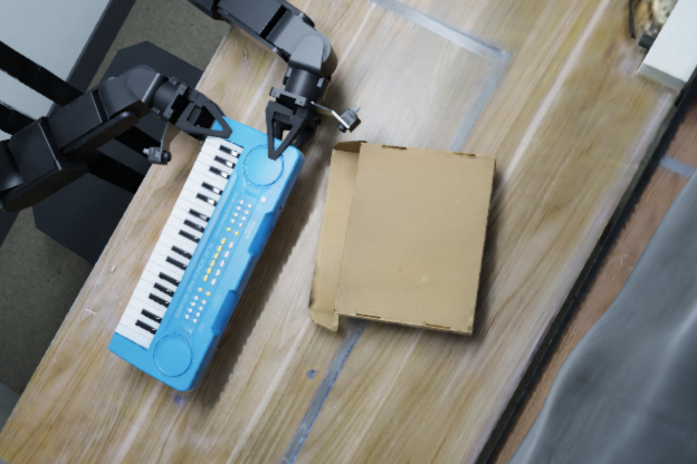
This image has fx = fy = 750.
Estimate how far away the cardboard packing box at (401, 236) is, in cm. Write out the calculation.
True span ≈ 28.1 cm
Opposite edges: (389, 323), (414, 147)
Span in the image = √((414 − 389)² + (323 − 147)²) = 178 px
Depth = focal length × true span ÷ span in the image = 750 × 28.1 ÷ 178 = 118.4 cm
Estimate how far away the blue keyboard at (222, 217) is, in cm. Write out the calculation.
True span ≈ 42.6 cm
Opposite edges: (149, 374), (263, 132)
Span in the image = √((263 − 149)² + (374 − 132)²) = 268 px
Depth = focal length × true span ÷ span in the image = 750 × 42.6 ÷ 268 = 119.2 cm
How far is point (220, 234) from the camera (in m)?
1.181
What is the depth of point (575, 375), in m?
0.964
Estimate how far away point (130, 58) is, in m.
2.071
